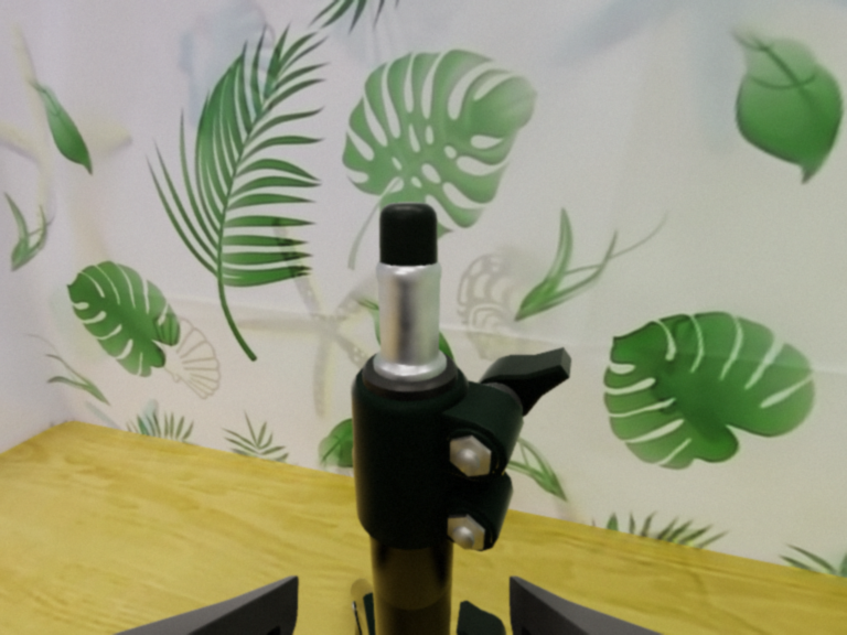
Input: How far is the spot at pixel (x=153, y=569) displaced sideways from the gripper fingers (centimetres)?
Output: 24.5 centimetres to the left, more or less.
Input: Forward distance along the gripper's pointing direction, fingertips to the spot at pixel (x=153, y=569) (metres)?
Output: 0.228 metres or so.
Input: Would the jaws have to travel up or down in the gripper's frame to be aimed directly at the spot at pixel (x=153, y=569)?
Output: To aim directly at the spot at pixel (x=153, y=569), the end effector must shift, in its own frame, down.
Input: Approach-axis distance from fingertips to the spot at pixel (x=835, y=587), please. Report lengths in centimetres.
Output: Close to 21.0 centimetres.
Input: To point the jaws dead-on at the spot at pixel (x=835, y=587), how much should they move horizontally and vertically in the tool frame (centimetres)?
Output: It's 37.0 centimetres to the right and 12.5 centimetres down in the gripper's frame.
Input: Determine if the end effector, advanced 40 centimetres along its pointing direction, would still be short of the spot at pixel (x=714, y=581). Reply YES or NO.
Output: NO
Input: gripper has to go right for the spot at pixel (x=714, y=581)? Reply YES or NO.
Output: YES
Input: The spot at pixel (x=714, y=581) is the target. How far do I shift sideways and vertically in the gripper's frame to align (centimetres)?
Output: To center the spot at pixel (x=714, y=581) on the tool axis, the gripper moves 26.7 centimetres to the right and 12.4 centimetres down.
